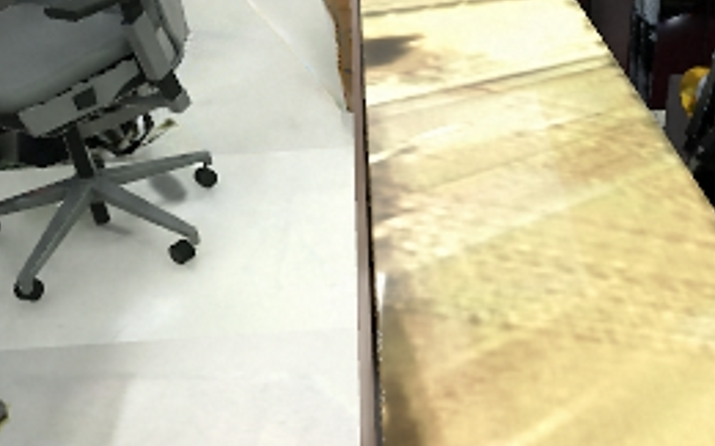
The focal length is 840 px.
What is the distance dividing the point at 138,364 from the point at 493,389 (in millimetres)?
1660

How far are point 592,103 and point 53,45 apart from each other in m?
1.732

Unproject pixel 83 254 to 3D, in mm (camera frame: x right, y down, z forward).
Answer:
(-699, 86, 2238)

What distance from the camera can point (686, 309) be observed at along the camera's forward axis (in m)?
0.308

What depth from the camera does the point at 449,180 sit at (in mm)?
407

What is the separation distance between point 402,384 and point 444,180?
141mm

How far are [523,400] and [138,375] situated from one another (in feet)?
5.383

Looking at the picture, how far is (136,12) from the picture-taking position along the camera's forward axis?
1.901 meters

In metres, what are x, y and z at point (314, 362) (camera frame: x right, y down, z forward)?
(-0.089, 0.296, 1.780)

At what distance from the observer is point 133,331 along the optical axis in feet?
6.374

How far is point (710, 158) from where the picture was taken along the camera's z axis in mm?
457

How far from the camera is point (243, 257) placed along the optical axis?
7.033 ft

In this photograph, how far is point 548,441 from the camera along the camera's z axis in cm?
26.2

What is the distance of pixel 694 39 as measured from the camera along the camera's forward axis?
1948 mm

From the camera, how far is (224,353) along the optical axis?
6.035 feet

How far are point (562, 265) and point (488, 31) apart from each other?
265 mm

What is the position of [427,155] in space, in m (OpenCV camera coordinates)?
(0.036, -0.034, 0.430)

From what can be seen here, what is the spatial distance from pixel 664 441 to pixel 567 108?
24.2 centimetres
